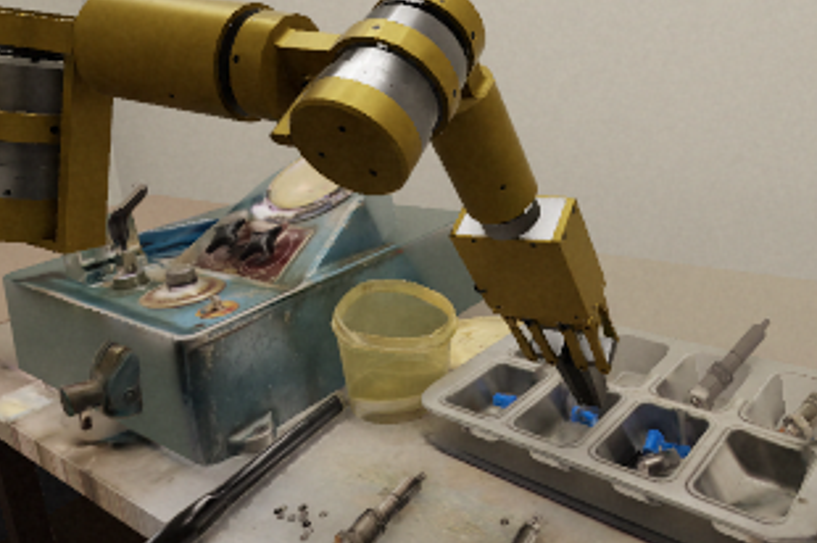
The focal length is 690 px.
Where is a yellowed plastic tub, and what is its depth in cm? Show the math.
Pixel: (404, 362)
Endpoints: (395, 280), (395, 423)
Apparent size = 423 − 280 = 143 px
Physical size ≈ 14.9 cm
Depth = focal length × physical size ÷ apparent size = 690 × 14.9 ÷ 143 = 71.9 cm
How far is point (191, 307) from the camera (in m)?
0.701
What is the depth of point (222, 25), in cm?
35.8
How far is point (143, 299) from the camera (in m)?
0.731
